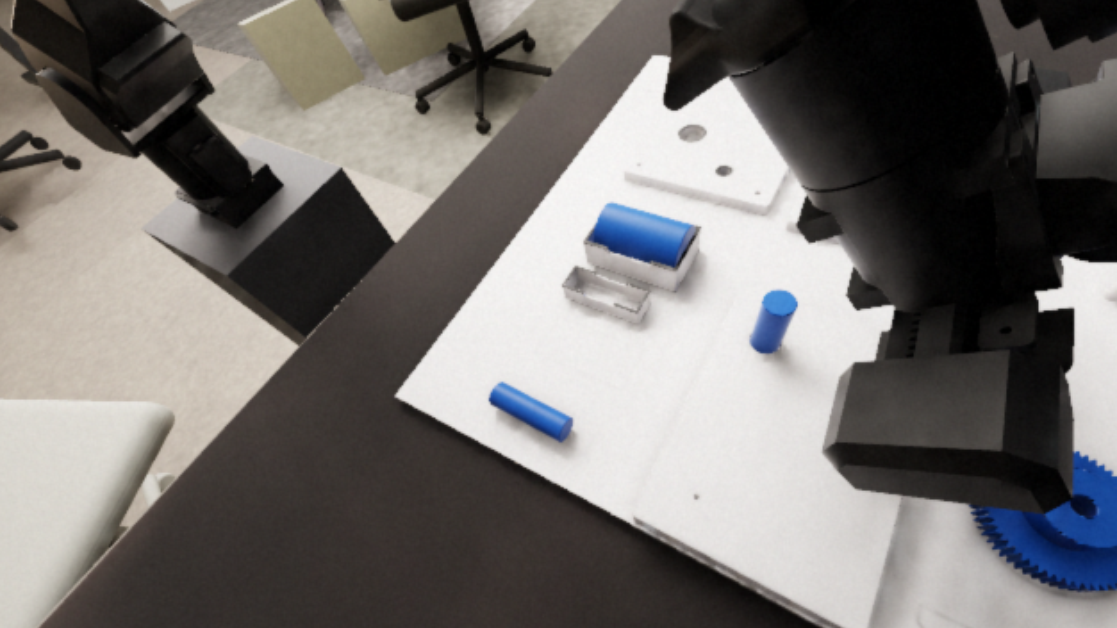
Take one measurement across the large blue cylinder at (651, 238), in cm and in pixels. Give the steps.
True size ≈ 5.9 cm
Edges: (596, 222), (685, 248)
Apparent size = √((685 − 596)² + (248 − 222)²) = 93 px
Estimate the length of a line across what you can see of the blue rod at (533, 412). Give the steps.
True size ≈ 5.1 cm
Edges: (490, 390), (569, 431)
Apparent size = √((569 − 490)² + (431 − 390)²) = 89 px
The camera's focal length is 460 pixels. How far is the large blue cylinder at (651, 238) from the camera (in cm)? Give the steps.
Depth = focal length × true size ÷ apparent size = 460 × 5.9 ÷ 93 = 29.2 cm
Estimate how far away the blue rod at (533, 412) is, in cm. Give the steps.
Depth = focal length × true size ÷ apparent size = 460 × 5.1 ÷ 89 = 26.4 cm
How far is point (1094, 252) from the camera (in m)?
0.13
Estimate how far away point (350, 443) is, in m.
0.29
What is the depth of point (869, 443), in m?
0.15
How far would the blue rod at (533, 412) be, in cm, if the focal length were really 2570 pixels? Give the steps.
Depth = focal length × true size ÷ apparent size = 2570 × 5.1 ÷ 89 = 147.3 cm
